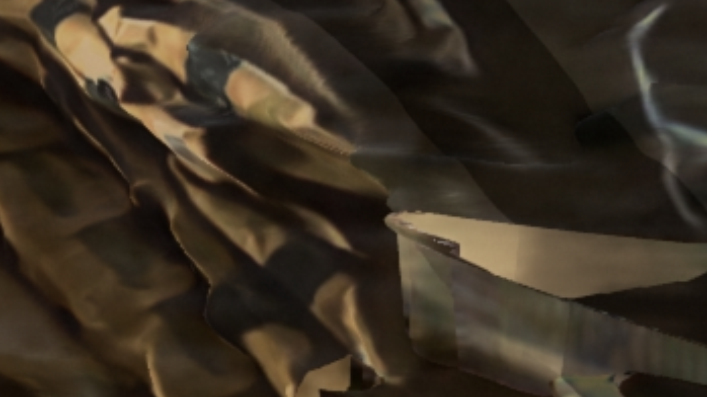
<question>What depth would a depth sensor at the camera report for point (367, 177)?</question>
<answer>about 145 centimetres</answer>
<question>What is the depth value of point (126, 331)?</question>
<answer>about 146 centimetres</answer>
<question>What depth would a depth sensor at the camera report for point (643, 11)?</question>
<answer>about 153 centimetres</answer>
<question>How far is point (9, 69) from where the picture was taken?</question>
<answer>about 157 centimetres</answer>
